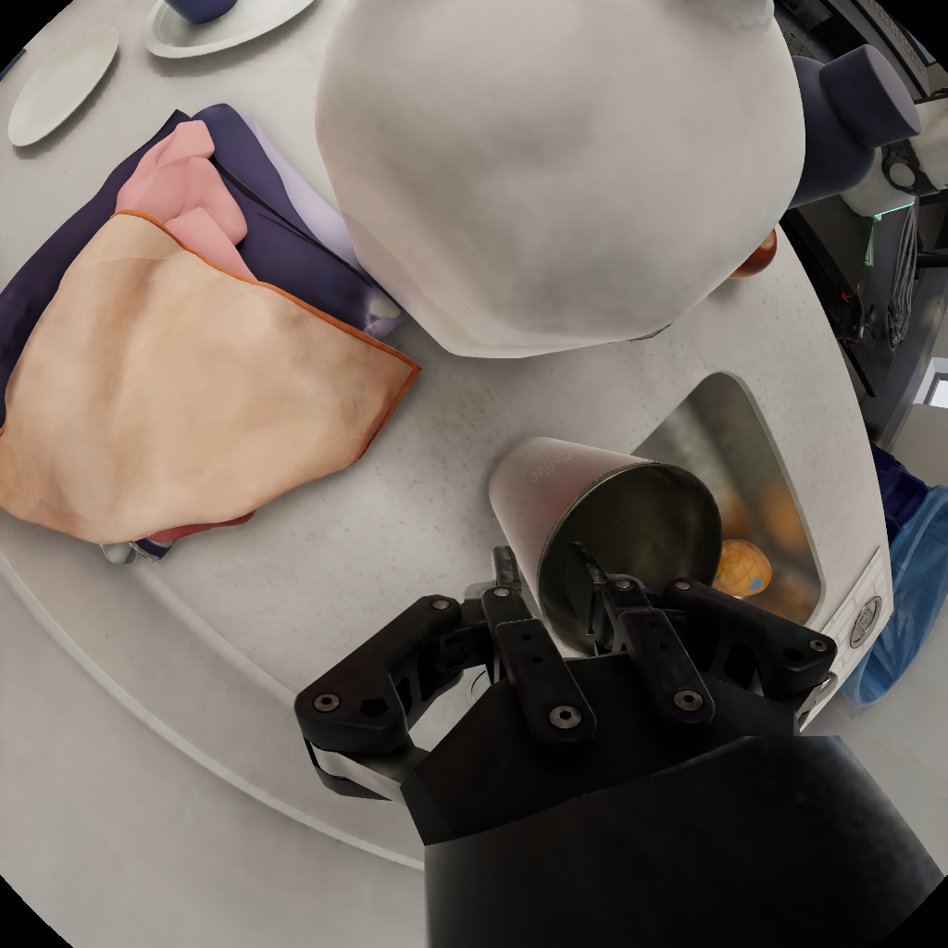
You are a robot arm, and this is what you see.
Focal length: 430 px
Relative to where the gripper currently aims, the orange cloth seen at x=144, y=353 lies 20 cm left and 10 cm up.
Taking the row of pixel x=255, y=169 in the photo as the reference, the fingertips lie below it.
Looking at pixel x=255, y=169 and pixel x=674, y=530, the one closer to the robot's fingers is pixel x=674, y=530.
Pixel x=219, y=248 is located 24 cm from the end effector's fingertips.
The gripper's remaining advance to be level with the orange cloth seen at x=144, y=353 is 3 cm.
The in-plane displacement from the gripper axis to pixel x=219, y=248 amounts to 17 cm left and 16 cm up.
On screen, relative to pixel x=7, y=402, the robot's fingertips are lower.
